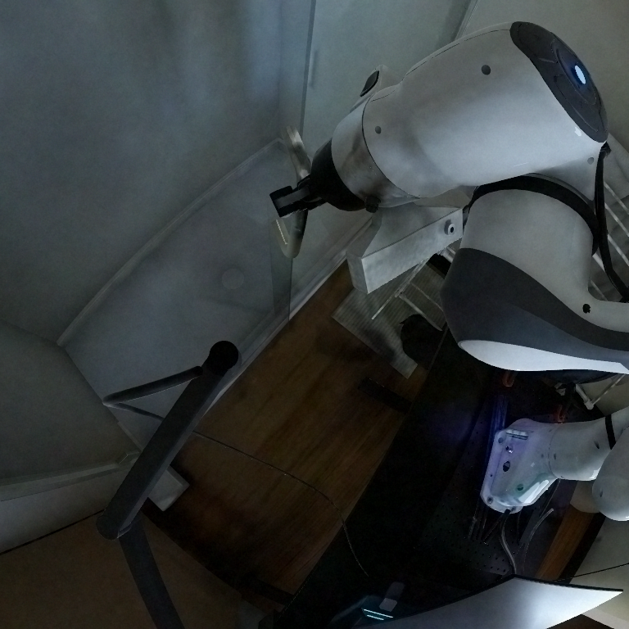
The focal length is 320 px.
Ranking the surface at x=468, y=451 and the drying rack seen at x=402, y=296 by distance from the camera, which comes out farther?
the drying rack seen at x=402, y=296

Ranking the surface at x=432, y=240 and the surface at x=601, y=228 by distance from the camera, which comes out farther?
the surface at x=432, y=240

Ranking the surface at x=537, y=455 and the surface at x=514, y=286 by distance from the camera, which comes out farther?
the surface at x=537, y=455

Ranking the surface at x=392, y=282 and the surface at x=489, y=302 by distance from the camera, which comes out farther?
the surface at x=392, y=282

